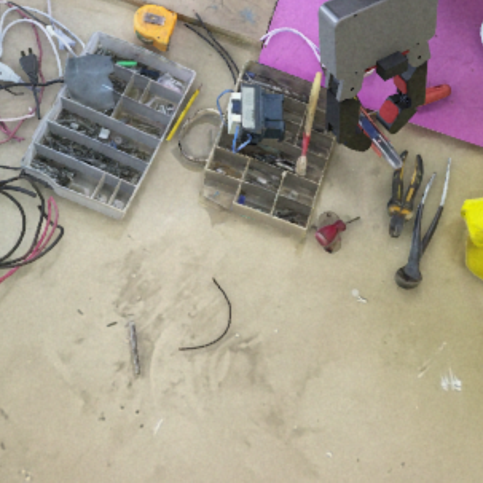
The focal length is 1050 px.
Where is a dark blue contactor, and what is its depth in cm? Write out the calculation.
Pixel: (249, 110)
Edges: (245, 83), (261, 140)
Apparent size = sqrt((261 - 245)**2 + (140 - 83)**2) = 59 px
Actual size ~ 9.4 cm
Depth = focal length * actual size / apparent size = 1050 * 9.4 / 59 = 167.3 cm
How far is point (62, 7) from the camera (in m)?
1.760
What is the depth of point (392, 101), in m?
1.645
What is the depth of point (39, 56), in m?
1.716
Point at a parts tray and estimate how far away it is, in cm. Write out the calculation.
Pixel: (80, 134)
Edges: (56, 97), (157, 148)
Apparent size = sqrt((157 - 56)**2 + (148 - 97)**2) = 113 px
Actual size ~ 17.6 cm
Depth = focal length * actual size / apparent size = 1050 * 17.6 / 113 = 163.5 cm
